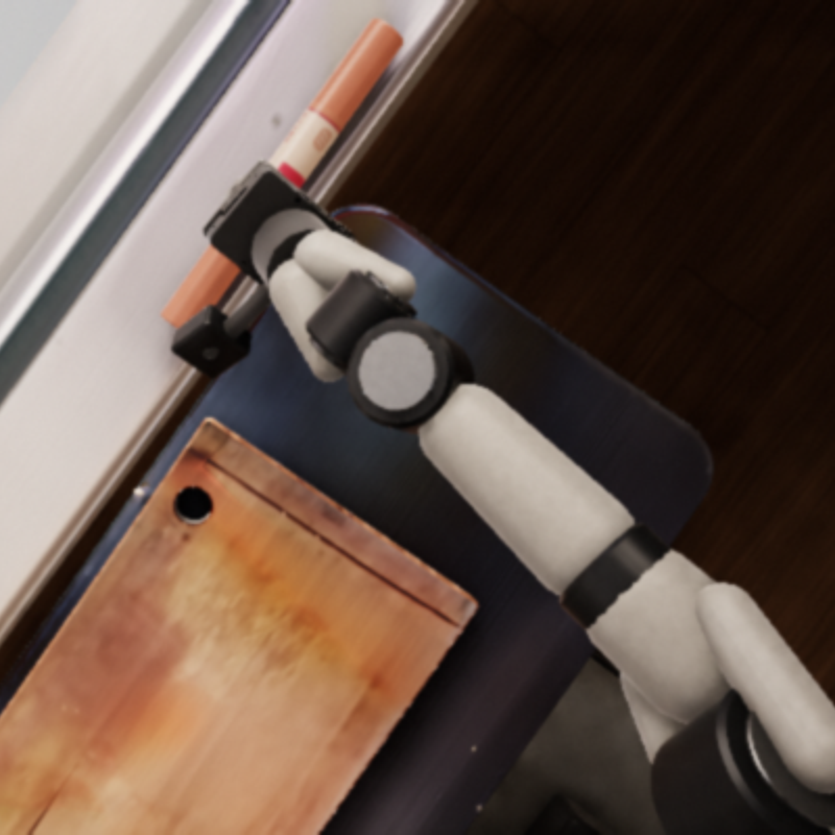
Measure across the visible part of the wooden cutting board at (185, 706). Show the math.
True size: about 26.1 cm
Endpoints: (64, 624), (336, 810)
Size in the image = sqrt((336 - 64)^2 + (810 - 624)^2) = 330 px
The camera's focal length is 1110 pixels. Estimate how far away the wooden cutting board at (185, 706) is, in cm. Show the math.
Distance from the camera = focal length * true size / size in the image = 1110 * 26.1 / 330 = 87.8 cm
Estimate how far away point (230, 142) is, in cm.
87.7
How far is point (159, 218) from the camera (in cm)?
87.8
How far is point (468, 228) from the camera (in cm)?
156.6
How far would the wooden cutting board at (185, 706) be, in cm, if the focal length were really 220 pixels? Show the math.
Distance from the camera = focal length * true size / size in the image = 220 * 26.1 / 330 = 17.4 cm
